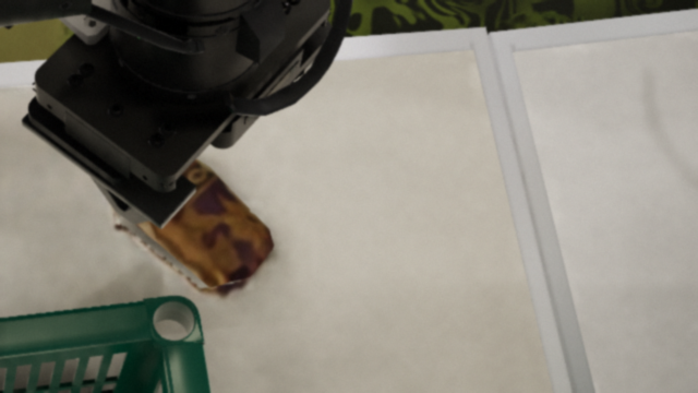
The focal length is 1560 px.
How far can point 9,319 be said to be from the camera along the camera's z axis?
0.615m

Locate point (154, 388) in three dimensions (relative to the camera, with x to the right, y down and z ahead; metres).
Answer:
(-0.080, 0.079, 0.640)

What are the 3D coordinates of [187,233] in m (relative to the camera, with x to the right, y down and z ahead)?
(-0.073, 0.016, 0.703)

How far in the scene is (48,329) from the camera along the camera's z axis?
0.616 metres

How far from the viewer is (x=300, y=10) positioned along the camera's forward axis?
0.592m

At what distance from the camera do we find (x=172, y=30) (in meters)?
0.528

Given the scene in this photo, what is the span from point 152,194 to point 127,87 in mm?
41

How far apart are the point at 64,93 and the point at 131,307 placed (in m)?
0.105

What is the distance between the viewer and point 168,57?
0.538 metres

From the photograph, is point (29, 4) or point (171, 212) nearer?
point (29, 4)

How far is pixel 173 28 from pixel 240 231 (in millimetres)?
195

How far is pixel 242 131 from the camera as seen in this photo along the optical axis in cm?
59.0

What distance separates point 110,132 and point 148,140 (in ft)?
0.046

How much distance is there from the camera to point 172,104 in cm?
56.7

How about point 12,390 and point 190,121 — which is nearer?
point 190,121

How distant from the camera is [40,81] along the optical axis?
0.563m

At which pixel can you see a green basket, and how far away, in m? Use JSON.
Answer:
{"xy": [132, 328], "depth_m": 0.623}
